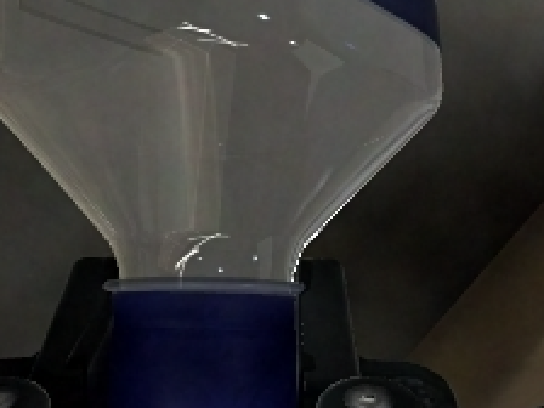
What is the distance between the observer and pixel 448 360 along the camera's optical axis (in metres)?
0.194

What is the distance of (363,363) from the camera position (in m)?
0.112

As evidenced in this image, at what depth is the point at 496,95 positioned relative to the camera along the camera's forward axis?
0.707ft

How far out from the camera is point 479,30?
0.215 m

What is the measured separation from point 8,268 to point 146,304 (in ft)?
0.245

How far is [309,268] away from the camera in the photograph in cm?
13.2

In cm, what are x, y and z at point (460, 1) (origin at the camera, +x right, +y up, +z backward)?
(4.8, 5.1, -21.4)

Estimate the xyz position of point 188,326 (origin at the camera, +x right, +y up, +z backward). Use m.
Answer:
(-0.011, -0.017, -0.116)

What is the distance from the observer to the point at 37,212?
0.604 ft

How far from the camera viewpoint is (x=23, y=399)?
94 millimetres

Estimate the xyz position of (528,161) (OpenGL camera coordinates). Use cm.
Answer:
(6.5, 1.1, -21.7)

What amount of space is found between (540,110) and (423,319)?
0.204 ft

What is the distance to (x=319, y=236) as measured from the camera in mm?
201

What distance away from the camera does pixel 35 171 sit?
0.184 m
